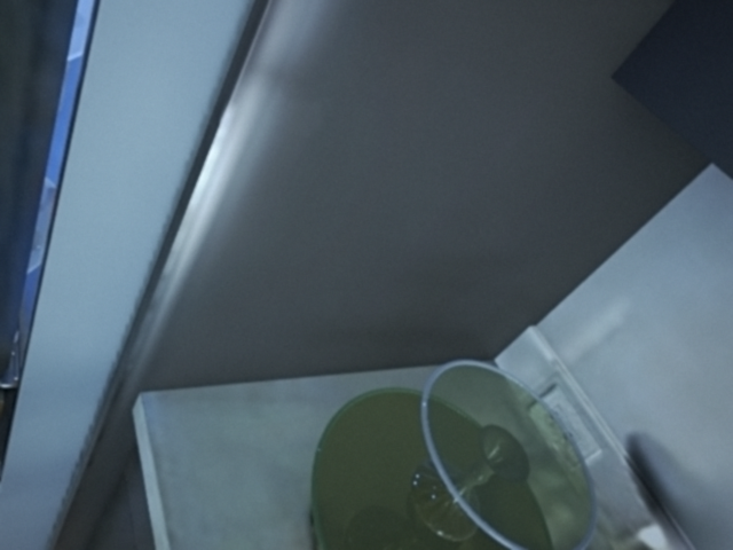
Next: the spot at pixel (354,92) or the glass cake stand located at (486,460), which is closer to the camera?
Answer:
The spot at pixel (354,92).
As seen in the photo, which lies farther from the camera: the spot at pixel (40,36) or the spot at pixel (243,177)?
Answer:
The spot at pixel (243,177).
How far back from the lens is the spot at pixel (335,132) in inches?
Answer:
17 in.
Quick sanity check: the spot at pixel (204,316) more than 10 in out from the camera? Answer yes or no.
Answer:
Yes.
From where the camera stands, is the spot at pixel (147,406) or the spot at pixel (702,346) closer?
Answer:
The spot at pixel (147,406).
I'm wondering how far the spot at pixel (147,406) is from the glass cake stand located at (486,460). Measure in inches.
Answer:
15 in.
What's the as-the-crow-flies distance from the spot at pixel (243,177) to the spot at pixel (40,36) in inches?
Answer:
6 in.
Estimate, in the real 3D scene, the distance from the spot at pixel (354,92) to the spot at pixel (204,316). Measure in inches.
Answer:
11 in.
